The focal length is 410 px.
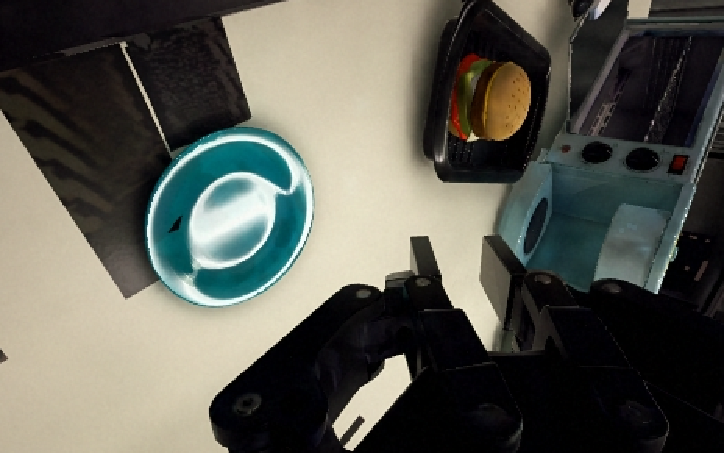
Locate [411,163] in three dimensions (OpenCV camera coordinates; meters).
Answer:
(0.046, -0.056, 0.379)

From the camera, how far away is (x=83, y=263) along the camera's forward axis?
0.639 feet

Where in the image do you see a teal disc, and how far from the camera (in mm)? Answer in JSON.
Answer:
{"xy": [212, 249], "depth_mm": 240}

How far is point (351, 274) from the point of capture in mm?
352

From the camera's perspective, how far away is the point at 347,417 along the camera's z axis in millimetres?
406

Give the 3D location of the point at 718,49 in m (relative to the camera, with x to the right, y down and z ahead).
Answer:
(0.542, -0.266, 0.622)

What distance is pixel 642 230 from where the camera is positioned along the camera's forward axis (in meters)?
0.469

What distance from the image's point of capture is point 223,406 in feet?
0.264

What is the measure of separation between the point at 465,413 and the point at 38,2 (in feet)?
3.245

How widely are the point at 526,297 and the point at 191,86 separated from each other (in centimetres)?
18.6

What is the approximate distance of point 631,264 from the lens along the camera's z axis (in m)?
0.468

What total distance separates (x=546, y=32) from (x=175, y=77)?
1.642ft

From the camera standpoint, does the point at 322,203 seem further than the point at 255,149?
Yes

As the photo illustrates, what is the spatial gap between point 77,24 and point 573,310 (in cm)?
99.1

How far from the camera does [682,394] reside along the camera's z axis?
98mm

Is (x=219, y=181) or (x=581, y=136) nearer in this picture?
(x=219, y=181)

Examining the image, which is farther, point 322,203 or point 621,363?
point 322,203

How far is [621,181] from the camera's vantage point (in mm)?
525

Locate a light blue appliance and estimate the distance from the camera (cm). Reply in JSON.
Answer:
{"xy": [618, 177], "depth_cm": 52.2}
